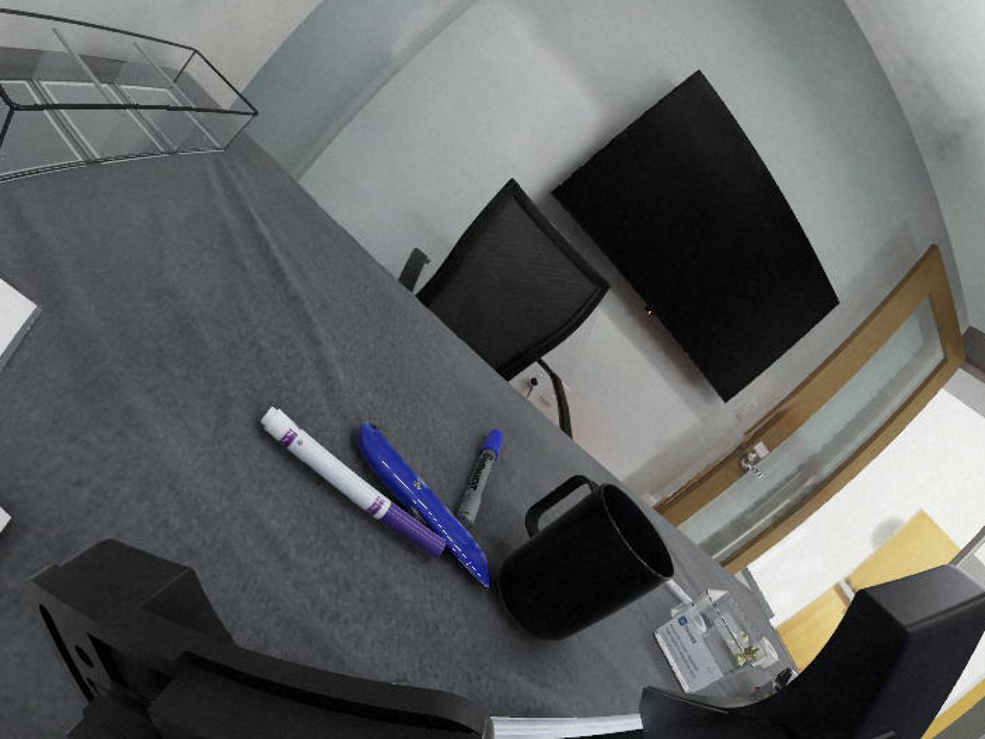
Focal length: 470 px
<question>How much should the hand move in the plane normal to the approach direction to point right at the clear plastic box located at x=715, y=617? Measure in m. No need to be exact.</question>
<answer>To line the gripper up with the clear plastic box located at x=715, y=617 in its own frame, it should move 0.18 metres right and 0.19 metres down.</answer>
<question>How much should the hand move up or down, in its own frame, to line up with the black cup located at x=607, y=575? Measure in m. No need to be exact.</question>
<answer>The TCP, moving up or down in the gripper's own frame to center on the black cup located at x=607, y=575, needs to go 0.05 metres down.</answer>
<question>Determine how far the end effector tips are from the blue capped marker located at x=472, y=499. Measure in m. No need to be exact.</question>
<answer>The straight-line distance between the gripper tips and the blue capped marker located at x=472, y=499 is 0.23 metres.</answer>
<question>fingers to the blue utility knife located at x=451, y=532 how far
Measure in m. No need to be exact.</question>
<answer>Measured at the fingertips, my distance to the blue utility knife is 0.18 metres.</answer>
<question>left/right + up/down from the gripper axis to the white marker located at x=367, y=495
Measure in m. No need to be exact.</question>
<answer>To point right at the white marker located at x=367, y=495, I need to shift 0.10 metres left and 0.01 metres up.</answer>
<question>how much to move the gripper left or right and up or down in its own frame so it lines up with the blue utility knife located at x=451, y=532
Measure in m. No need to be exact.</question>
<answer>To line the gripper up with the blue utility knife located at x=451, y=532 in its own frame, it should move 0.06 metres left and 0.03 metres down.</answer>
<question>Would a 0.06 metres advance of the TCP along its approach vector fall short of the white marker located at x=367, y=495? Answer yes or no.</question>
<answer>yes</answer>
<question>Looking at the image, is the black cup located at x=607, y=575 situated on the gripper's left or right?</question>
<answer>From the hand's current position, the black cup located at x=607, y=575 is to the right.</answer>
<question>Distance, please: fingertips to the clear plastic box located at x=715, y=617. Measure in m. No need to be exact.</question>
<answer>The gap from the gripper tips to the clear plastic box located at x=715, y=617 is around 0.36 metres.</answer>
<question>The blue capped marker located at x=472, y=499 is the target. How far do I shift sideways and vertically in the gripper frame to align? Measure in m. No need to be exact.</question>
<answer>To line the gripper up with the blue capped marker located at x=472, y=499 in its own frame, it should move 0.05 metres left and 0.03 metres down.</answer>
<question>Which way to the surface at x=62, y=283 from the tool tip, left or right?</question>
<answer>To bring the tool in line with the surface at x=62, y=283, nudge it left.</answer>
